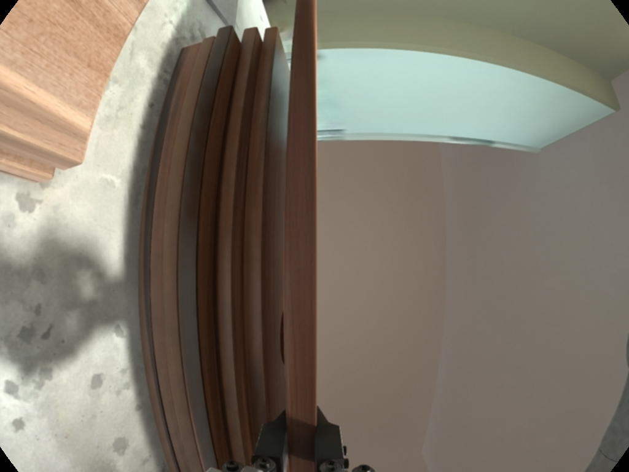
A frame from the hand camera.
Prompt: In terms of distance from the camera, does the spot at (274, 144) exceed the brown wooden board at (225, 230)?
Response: yes

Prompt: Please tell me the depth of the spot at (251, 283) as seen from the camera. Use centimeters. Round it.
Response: approximately 19 centimeters

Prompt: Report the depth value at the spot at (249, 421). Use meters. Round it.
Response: approximately 0.17 meters

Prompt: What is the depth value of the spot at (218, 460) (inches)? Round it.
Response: approximately 5 inches

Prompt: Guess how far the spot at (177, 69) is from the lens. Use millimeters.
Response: approximately 200 millimeters

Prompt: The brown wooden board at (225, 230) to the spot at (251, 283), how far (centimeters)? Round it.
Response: approximately 4 centimeters

